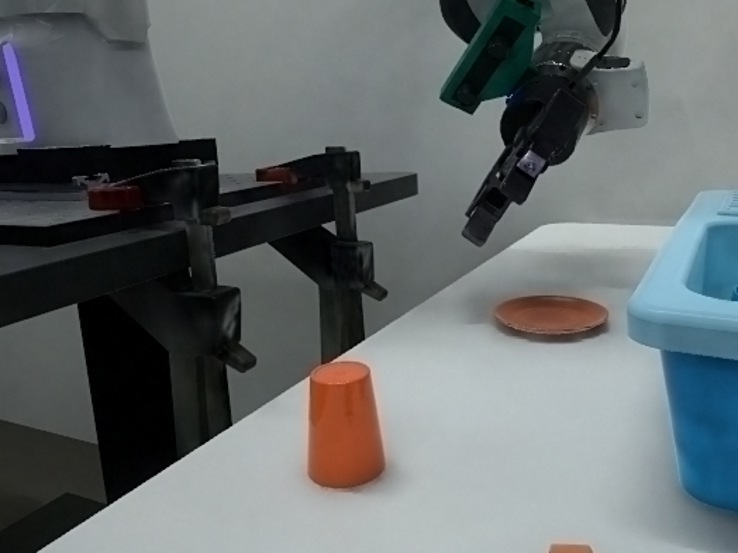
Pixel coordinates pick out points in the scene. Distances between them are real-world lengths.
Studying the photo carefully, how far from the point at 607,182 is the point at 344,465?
0.803 m

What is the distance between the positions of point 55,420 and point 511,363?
1762 mm

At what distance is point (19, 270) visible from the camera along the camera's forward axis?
0.334 metres

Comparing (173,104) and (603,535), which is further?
(173,104)

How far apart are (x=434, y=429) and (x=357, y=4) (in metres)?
0.943

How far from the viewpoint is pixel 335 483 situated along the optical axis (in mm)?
321

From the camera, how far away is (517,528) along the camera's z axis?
0.279 meters

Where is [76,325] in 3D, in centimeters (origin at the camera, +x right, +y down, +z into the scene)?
(-74.8, 12.5, 174.2)

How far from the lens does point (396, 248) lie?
1.203m

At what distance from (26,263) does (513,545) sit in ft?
0.913

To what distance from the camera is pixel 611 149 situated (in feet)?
3.154

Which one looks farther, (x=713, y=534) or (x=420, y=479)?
(x=420, y=479)

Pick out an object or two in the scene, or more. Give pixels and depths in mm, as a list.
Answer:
- orange plate (537, 308): 569 mm

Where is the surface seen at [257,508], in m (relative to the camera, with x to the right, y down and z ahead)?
(-0.052, 0.110, 0.313)

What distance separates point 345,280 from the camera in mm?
584

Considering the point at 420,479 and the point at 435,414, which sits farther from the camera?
the point at 435,414

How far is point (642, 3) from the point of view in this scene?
34.97 inches

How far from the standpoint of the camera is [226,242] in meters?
0.463
